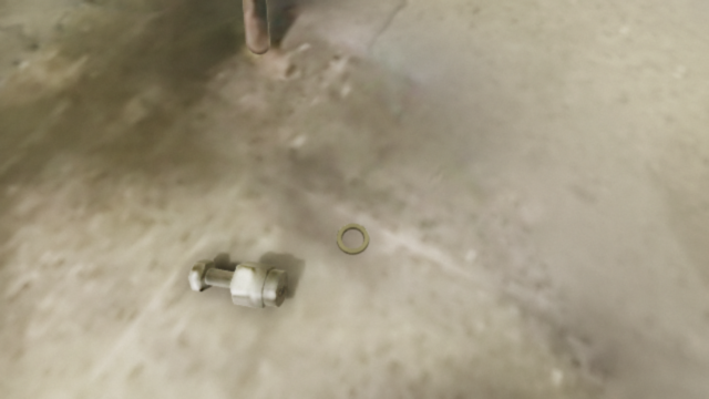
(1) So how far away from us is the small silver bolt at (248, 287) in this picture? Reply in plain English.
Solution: Measured from the camera, the small silver bolt at (248, 287) is 18 cm away.
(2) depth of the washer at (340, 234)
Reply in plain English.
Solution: The washer at (340, 234) has a depth from the camera of 21 cm.
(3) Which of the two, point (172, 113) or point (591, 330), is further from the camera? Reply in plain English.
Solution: Ranking point (172, 113) and point (591, 330) by depth, the farther comes out as point (172, 113).
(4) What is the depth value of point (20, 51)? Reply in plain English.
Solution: The camera is separated from point (20, 51) by 28 cm.
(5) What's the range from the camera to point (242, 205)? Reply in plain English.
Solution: The range from the camera to point (242, 205) is 22 cm.
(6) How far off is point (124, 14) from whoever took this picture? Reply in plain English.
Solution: The z-distance from the camera to point (124, 14) is 29 cm.
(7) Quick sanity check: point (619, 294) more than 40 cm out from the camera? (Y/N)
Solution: N
